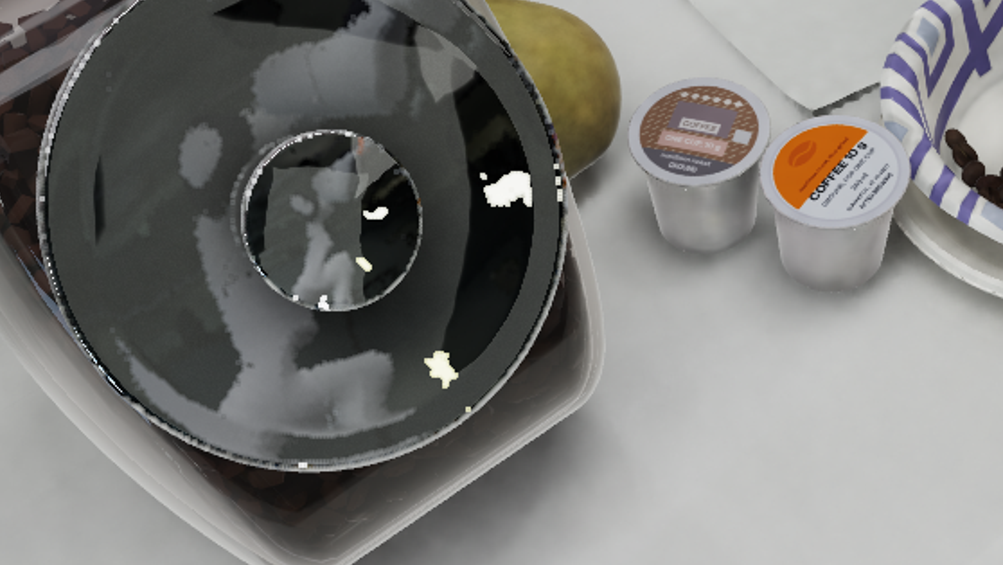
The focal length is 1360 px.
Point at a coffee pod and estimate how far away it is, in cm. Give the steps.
Pixel: (698, 126)
Edge pixels: (699, 77), (699, 253)
Size in the image = 253 - 77 = 176 px
True size ≈ 6.3 cm
Depth = focal length × true size / size in the image = 1360 × 6.3 / 176 = 48.7 cm
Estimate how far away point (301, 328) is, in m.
0.333
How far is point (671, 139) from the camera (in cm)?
47.5
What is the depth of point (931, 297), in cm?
48.5
